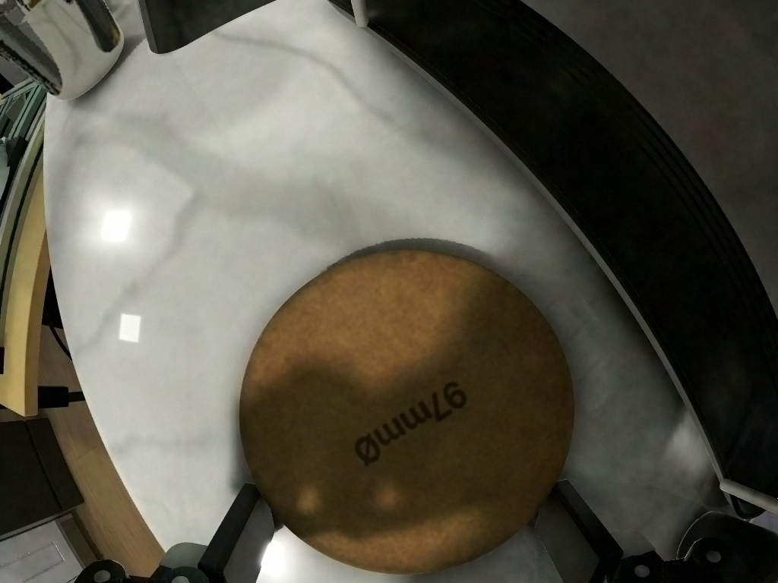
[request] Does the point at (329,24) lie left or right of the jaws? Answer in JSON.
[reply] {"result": "left"}
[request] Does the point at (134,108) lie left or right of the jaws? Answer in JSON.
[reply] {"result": "left"}
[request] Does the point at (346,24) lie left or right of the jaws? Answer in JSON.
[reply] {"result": "left"}
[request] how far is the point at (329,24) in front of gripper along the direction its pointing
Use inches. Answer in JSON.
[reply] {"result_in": 1.8}
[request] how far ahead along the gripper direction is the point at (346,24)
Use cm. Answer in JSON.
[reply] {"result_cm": 4.5}
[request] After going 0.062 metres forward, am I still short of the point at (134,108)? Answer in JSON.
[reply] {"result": false}
